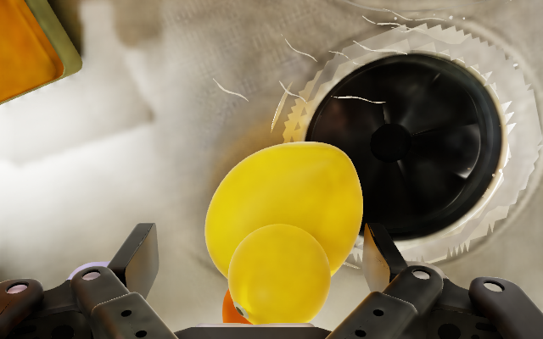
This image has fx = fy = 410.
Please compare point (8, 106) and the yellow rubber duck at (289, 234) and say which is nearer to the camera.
The yellow rubber duck at (289, 234) is closest.

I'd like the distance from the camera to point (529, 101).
Roughly 169 mm.

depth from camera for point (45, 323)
Maybe 114 mm.

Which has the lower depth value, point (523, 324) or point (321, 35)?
It looks like point (523, 324) is nearer.

